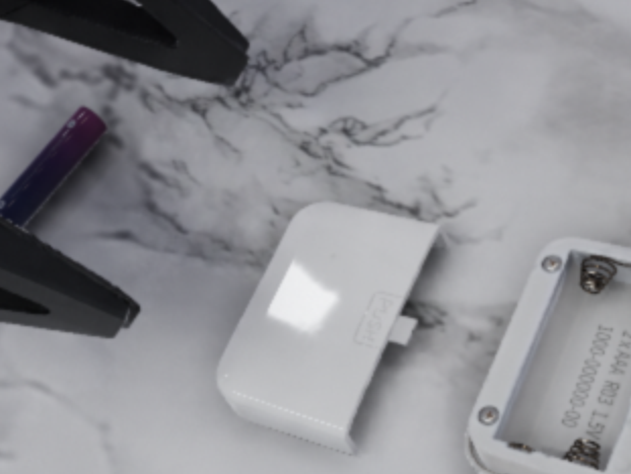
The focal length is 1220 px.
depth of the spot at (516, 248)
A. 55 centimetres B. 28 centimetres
B. 28 centimetres
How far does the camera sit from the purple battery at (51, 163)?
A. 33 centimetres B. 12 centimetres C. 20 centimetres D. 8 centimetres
A. 33 centimetres
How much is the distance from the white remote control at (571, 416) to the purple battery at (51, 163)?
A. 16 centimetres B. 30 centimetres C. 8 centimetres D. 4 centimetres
A. 16 centimetres
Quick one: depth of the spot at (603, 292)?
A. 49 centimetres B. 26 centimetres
B. 26 centimetres
